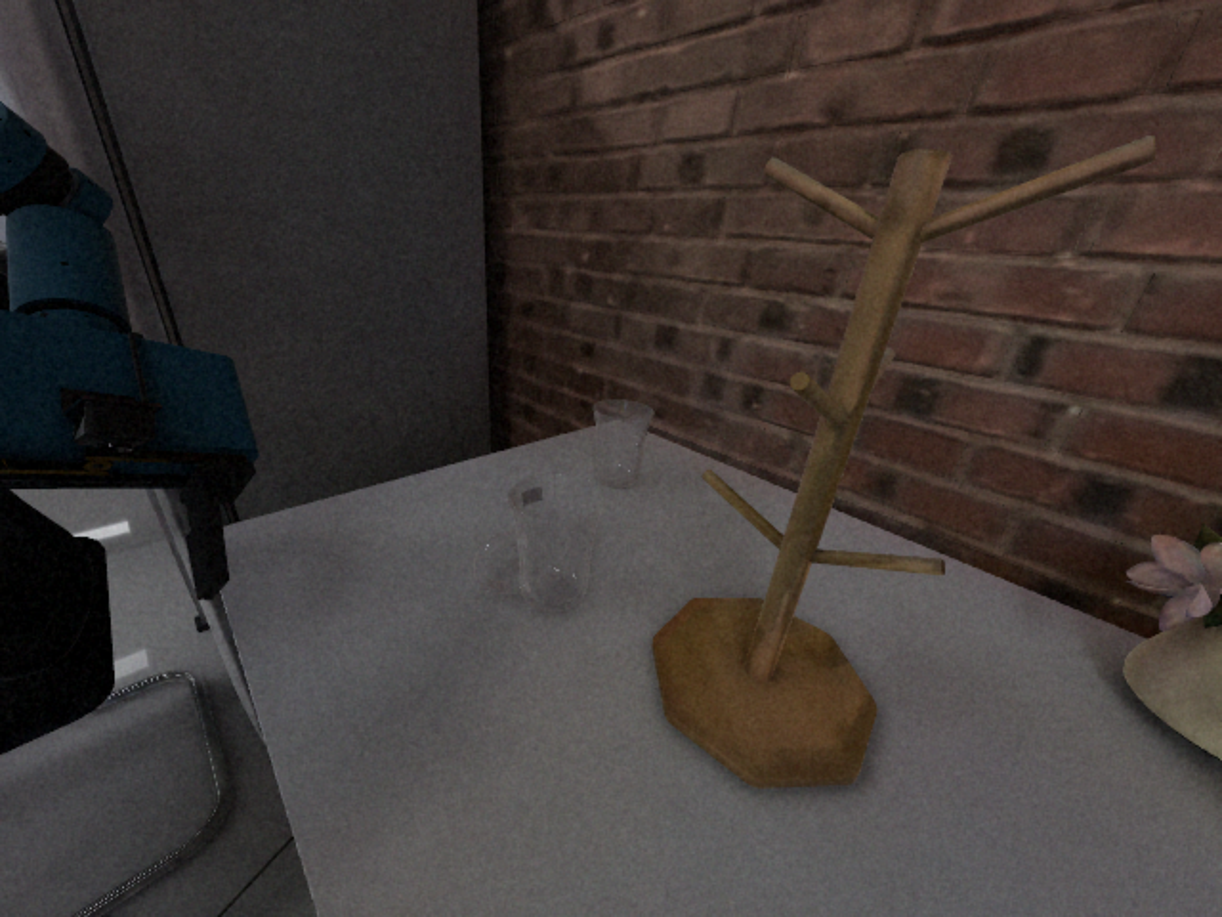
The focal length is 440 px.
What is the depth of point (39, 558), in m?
0.75
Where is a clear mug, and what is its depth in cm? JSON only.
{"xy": [554, 539], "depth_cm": 34.2}
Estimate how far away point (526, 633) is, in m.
0.36
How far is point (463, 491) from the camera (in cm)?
56.1
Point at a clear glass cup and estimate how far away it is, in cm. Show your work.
Position in the image: (619, 463)
Edges: (624, 399), (624, 487)
Span in the image = 487 - 399 = 88 px
Actual span ≈ 12.3 cm
Depth = focal length · actual span / span in the image = 440 · 12.3 / 88 = 61.5 cm
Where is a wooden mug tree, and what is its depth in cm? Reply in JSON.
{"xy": [707, 667], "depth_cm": 33.7}
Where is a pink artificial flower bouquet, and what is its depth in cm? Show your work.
Position in the image: (1188, 570)
Edges: (1174, 537), (1174, 628)
Span in the image = 628 - 537 = 91 px
Actual span ≈ 6.4 cm
Depth = focal length · actual span / span in the image = 440 · 6.4 / 91 = 30.9 cm
